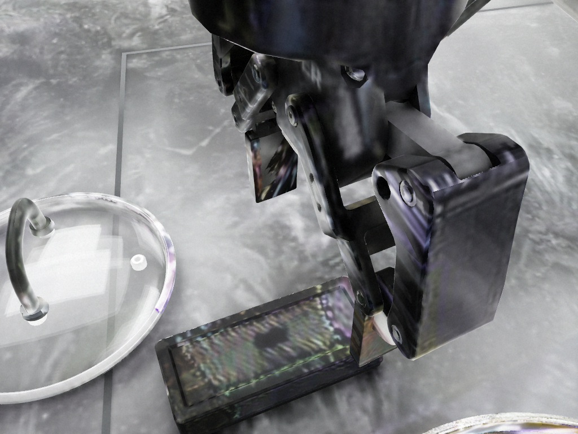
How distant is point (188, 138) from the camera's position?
1.599 feet

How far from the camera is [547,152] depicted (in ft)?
1.513

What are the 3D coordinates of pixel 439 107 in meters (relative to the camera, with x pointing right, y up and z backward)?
(0.139, 0.101, -0.509)

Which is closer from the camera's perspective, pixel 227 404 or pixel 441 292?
pixel 441 292

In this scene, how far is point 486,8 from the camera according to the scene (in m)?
0.644

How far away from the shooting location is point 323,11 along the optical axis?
0.114m

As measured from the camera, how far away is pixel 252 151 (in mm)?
233

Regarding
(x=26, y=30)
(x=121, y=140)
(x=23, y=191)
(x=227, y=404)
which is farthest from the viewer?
(x=26, y=30)

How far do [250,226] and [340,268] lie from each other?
0.076m

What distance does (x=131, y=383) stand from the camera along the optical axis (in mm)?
325

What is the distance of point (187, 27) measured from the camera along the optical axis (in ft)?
2.066

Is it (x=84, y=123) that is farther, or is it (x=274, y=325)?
(x=84, y=123)

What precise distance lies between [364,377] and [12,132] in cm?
38.4

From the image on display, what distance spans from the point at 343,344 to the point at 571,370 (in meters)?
0.137

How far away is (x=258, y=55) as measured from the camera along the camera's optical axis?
0.168 meters

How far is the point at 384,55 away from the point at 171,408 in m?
0.226

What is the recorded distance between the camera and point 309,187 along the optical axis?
6.40 inches

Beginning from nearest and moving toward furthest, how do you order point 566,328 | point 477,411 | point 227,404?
1. point 227,404
2. point 477,411
3. point 566,328

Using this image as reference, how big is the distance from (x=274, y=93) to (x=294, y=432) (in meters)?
0.199

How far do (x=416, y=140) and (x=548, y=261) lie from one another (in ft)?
0.983

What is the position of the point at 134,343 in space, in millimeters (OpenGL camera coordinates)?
(-92, -75, -328)

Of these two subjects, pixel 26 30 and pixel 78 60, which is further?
pixel 26 30

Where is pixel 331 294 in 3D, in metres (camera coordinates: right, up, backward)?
(0.025, -0.047, -0.334)
